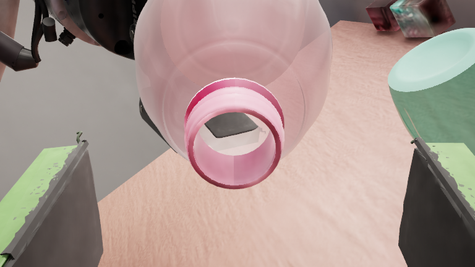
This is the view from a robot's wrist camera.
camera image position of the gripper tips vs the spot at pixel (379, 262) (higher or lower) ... higher
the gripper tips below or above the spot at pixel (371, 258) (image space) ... above
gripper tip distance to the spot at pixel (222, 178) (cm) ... 4
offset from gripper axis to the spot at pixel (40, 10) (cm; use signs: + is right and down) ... (-14, 2)
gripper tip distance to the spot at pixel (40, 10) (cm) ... 30
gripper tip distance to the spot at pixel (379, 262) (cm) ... 36
